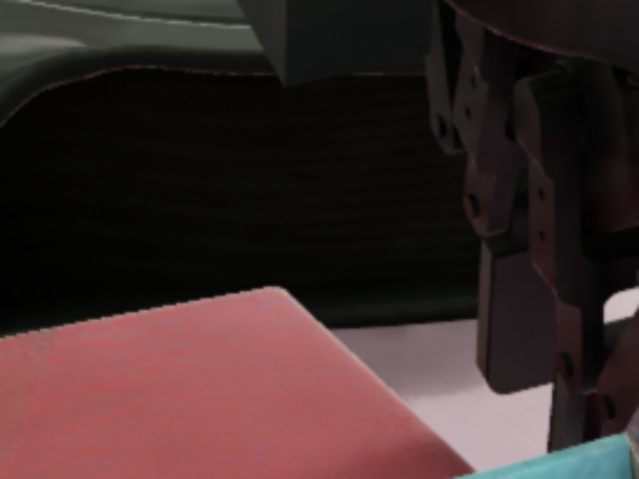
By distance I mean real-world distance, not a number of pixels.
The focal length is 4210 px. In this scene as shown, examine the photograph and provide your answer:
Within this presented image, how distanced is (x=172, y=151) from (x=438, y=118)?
0.206 meters

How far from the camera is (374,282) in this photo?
1029mm

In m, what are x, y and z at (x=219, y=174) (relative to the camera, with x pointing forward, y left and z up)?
(1.014, 0.024, 0.016)

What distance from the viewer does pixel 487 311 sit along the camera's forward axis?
0.820 meters

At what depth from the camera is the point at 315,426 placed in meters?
0.835

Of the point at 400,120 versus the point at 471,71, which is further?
the point at 400,120

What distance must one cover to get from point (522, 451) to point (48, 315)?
158 mm

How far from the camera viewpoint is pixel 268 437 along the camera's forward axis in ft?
2.731

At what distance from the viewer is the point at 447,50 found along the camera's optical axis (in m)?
0.805

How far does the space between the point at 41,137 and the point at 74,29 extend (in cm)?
4.1

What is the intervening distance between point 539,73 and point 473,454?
19.9 centimetres

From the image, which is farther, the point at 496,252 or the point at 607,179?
the point at 496,252

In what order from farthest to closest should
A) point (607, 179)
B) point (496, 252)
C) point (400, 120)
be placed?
point (400, 120) > point (496, 252) > point (607, 179)

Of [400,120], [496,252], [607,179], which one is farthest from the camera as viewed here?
[400,120]

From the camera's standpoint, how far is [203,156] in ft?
3.315

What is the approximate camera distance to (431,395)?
3.209 ft

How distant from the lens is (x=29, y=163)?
1.021 metres

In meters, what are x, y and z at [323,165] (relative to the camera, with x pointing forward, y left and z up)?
(1.007, -0.001, 0.018)

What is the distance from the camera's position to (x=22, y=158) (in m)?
1.021

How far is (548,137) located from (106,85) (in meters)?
0.278

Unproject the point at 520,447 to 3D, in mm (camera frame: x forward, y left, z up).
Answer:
(942, -45, -47)
